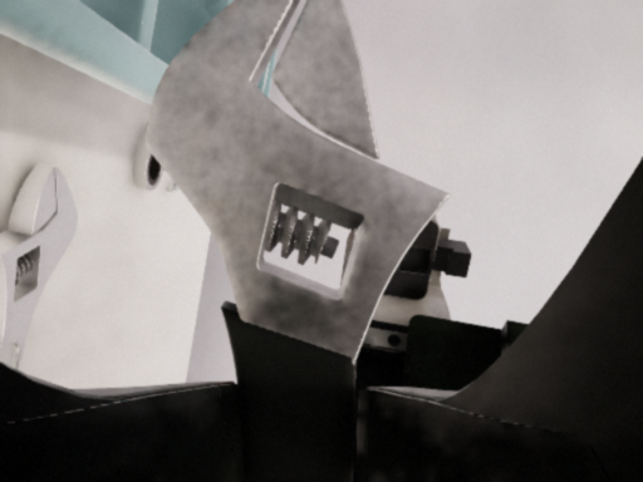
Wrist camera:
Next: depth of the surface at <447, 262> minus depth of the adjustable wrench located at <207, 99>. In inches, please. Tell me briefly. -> I'd say 7.6 inches.
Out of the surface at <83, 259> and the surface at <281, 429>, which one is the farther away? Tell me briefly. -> The more distant is the surface at <83, 259>.
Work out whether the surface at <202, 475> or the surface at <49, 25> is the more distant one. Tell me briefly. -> I'd go with the surface at <49, 25>.
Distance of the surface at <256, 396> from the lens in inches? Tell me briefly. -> 4.0 inches, roughly.
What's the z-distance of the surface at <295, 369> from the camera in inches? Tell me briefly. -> Its depth is about 4.0 inches.
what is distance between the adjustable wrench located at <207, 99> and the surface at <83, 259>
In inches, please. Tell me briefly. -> Best guess: 12.0 inches.
